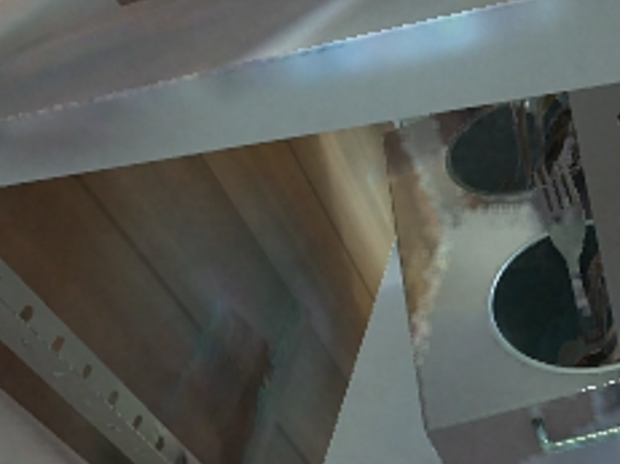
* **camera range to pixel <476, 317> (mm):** 456
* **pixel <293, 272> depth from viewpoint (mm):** 636
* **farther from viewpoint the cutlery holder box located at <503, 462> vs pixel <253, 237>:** pixel <253, 237>
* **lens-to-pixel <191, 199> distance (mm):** 527
